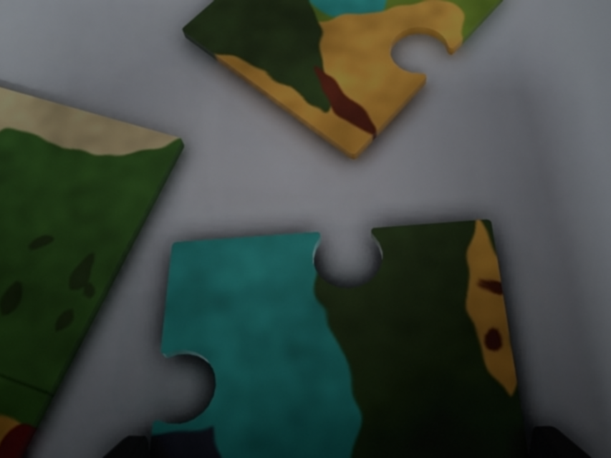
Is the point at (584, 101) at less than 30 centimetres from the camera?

yes

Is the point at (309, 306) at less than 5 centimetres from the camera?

no

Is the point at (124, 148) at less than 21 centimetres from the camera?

yes

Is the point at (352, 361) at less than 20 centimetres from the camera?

yes

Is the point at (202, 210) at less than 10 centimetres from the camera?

no

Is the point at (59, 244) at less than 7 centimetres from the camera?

no

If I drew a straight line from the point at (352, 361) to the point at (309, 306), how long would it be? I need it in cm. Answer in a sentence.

The actual distance between the point at (352, 361) and the point at (309, 306) is close to 1.2 centimetres.

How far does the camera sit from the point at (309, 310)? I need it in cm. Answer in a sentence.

The point at (309, 310) is at a depth of 12.6 centimetres.

